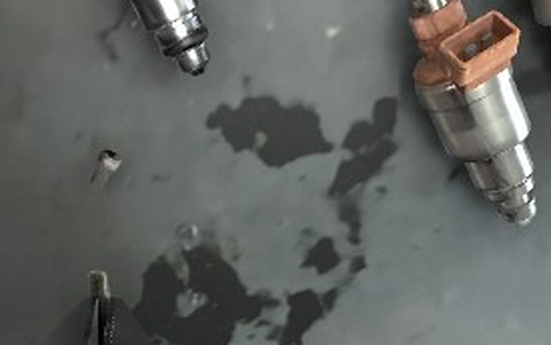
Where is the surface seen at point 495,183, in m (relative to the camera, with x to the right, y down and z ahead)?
(0.061, 0.004, 0.228)

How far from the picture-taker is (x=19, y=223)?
0.225 meters

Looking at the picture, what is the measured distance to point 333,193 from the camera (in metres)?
0.241

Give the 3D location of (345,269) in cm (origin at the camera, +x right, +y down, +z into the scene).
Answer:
(2.2, 3.2, 25.0)

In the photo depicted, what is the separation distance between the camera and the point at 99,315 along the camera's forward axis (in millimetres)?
139

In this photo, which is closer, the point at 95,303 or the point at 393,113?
the point at 95,303

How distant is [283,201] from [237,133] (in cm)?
2.7

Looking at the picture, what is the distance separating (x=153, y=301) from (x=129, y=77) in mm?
75

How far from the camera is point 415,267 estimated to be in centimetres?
25.5

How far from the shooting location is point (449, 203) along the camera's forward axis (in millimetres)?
249

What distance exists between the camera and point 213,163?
0.757ft

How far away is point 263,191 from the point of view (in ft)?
0.776

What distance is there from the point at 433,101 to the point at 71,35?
0.103 m

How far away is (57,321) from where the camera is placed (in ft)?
0.782

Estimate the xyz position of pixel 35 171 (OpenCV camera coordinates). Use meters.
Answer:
(-0.074, -0.001, 0.221)

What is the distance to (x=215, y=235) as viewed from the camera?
0.239 metres

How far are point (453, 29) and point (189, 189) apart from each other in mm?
86

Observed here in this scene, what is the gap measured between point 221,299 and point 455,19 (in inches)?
4.31

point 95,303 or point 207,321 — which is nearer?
point 95,303
